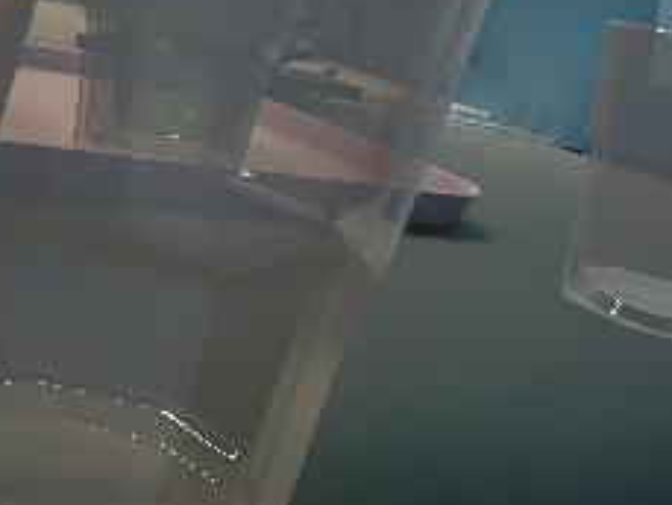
Prompt: distance from the clear glass near (177,74) to point (561,342) (centimetres)? Digits only.
Response: 24.6

Prompt: From this vantage point, how far off is point (561,342) (centimetres)? Digits only.
Response: 35.1

Prompt: Find the distance between point (468,356) and the camera. [centimetres] Digits only.
Response: 31.2

Prompt: Is point (573,456) nearer the camera than the clear glass near (177,74), or is it the reverse?
Response: clear glass near (177,74)

Prompt: Is point (517,206) nearer to the point the photo was taken from than point (382,477)? Answer yes or no.
Response: No.

Prompt: Looking at this photo, what's the depth of point (556,292) (centimetres)? Digits only.
Response: 41.5

Prompt: Next, the distance between point (382,477) and point (556,292). [centimetres] Digits only.
Response: 20.7

